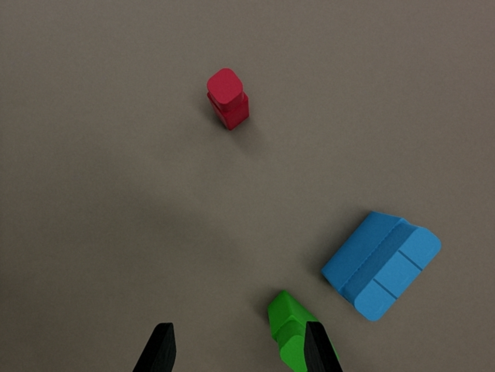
the blue block seen at 388,272 forward distance from tips along the tool axis	5.6 cm.
the blue block seen at 388,272 left/right of gripper	Right.
axial distance tip to the spot at 422,205	11.9 cm.
hand-frame displacement to the spot at 315,17	Right by 8.3 cm, up by 23.2 cm, forward by 17.0 cm.
